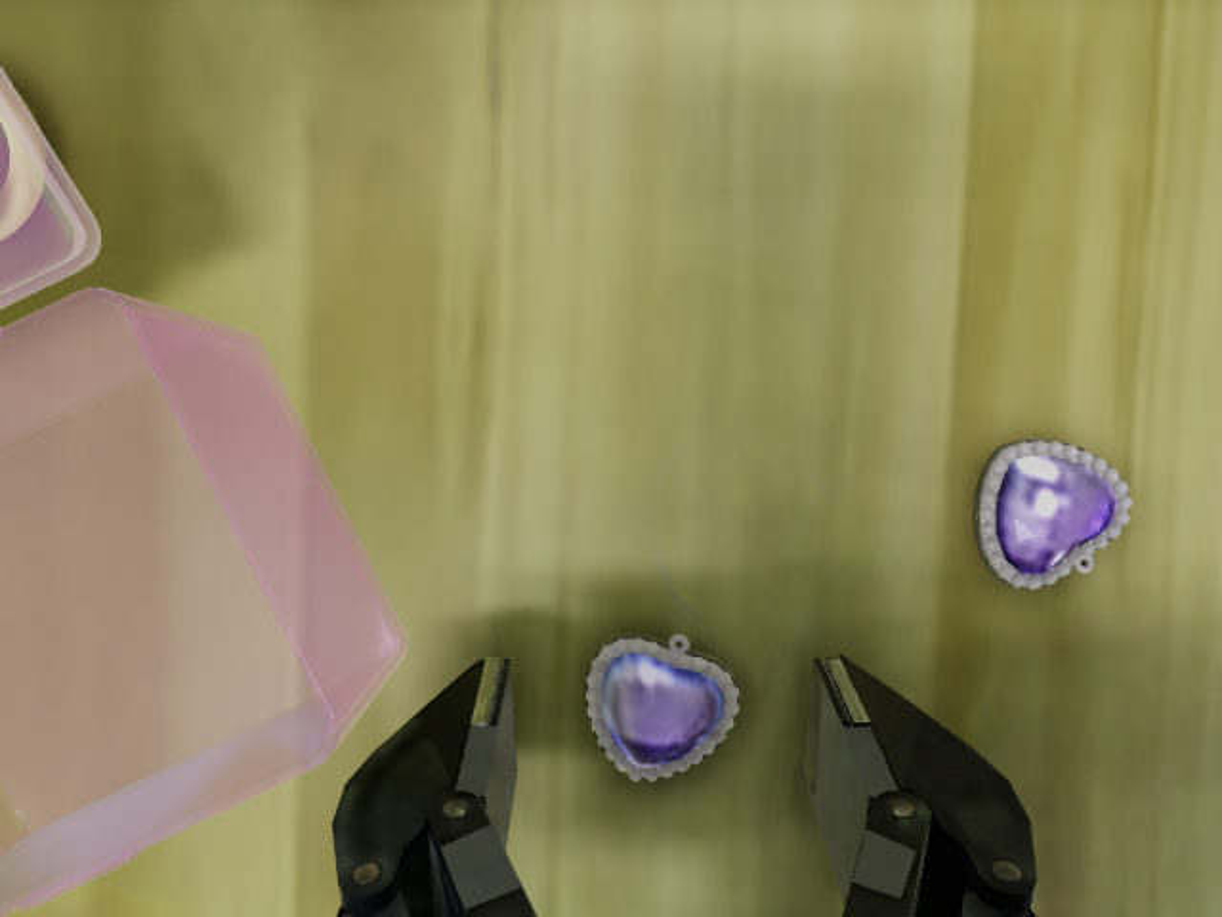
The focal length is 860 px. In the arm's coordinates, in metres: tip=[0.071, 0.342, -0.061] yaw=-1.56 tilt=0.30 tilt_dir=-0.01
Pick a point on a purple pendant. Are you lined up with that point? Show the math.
Purple pendant: pixel (648, 709)
Going straight down, the gripper lands at: (658, 695)
Error right in the picture ≈ -0.002 m
Error up in the picture ≈ -0.003 m
Picture right, in the arm's axes = (cos(yaw), sin(yaw)) = (cos(-1.56), sin(-1.56)) = (0.011, -1.000)
Picture up, in the arm's axes = (-sin(yaw), cos(yaw)) = (1.000, 0.011)
Move = error right * picture right + error up * picture up = -0.002 * (0.011, -1.000) + (-0.003) * (1.000, 0.011) = (-0.003, 0.002) m
Target = tip + move = (0.071, 0.342) + (-0.003, 0.002) = (0.068, 0.344) m
Length of the move = sqrt((-0.003)^2 + 0.002^2) = 0.004 m
Lined up (within 0.02 m)? 0.004 < 0.02, so yes
